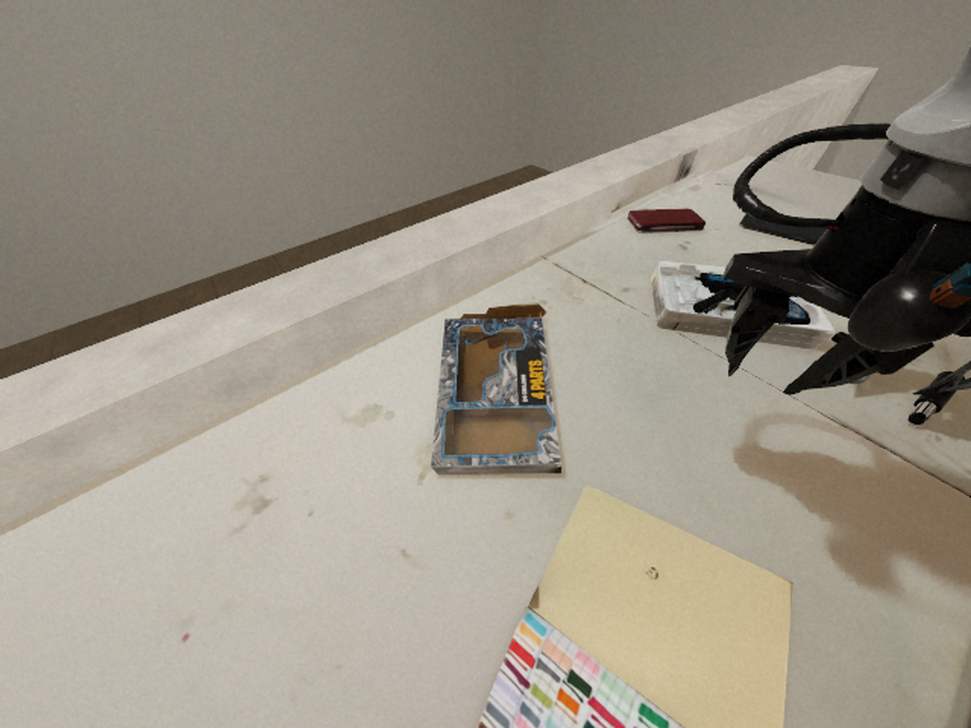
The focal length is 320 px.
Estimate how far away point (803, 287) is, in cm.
22.2
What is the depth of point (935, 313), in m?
0.157
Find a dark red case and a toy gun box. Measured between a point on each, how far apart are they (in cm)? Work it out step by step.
Dark red case: at (692, 223), depth ≈ 73.4 cm
Toy gun box: at (487, 419), depth ≈ 44.4 cm
Offset across the image ≈ 60.9 cm
Depth offset = 73.4 − 44.4 = 29.0 cm
Distance = √(offset across the image² + depth offset²) = √(60.9² + 29.0²) = 67.5 cm
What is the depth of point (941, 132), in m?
0.153
